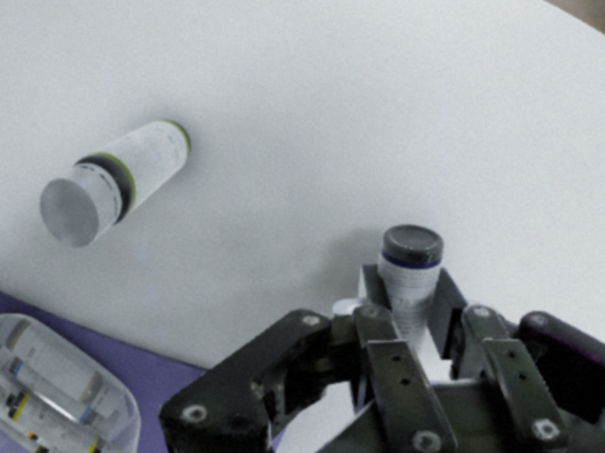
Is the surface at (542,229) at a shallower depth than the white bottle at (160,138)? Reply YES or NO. NO
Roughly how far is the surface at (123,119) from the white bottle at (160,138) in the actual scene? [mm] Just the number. 39
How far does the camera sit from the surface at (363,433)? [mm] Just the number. 77
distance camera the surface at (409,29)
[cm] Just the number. 14.6
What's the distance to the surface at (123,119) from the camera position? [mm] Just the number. 168
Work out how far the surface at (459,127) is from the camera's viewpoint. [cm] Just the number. 16.0
